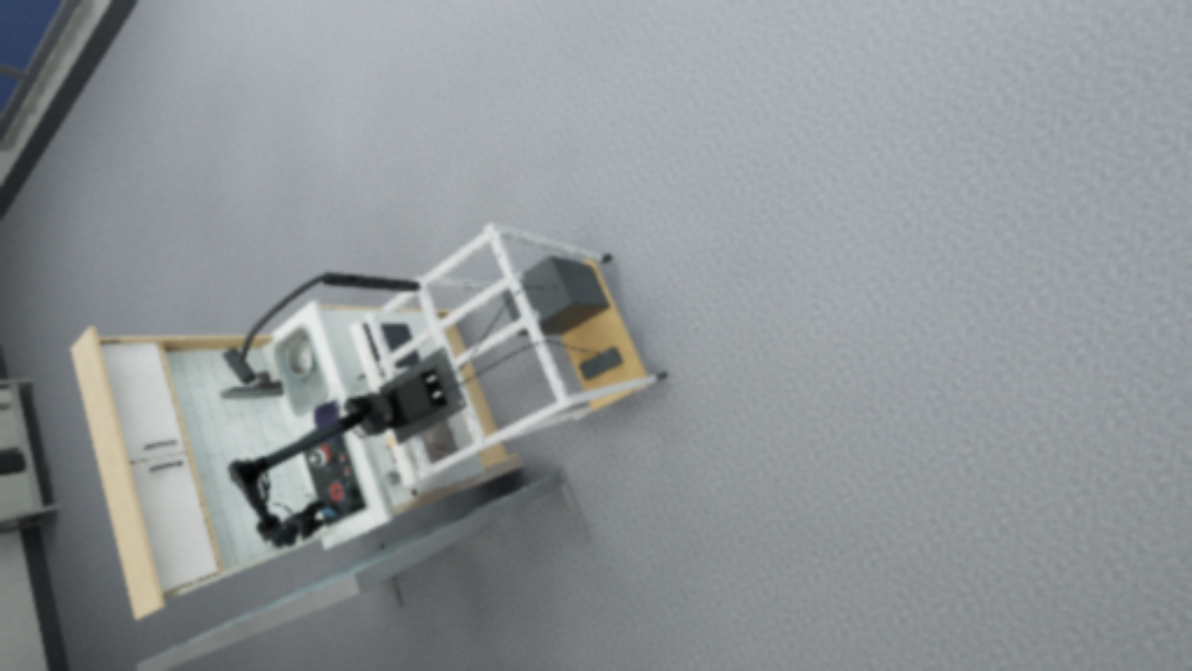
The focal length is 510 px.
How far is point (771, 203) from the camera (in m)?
1.53
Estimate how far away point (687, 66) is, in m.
1.64
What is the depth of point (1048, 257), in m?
1.25
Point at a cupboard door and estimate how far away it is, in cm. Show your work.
Location: (168, 495)
Opposite edges: (159, 459), (190, 582)
Span in pixels = sqrt((190 - 159)^2 + (582 - 459)^2) = 127 px
Real span: about 28.9 cm
Distance from the camera = focal length * real span / span in pixels = 510 * 28.9 / 127 = 116.1 cm
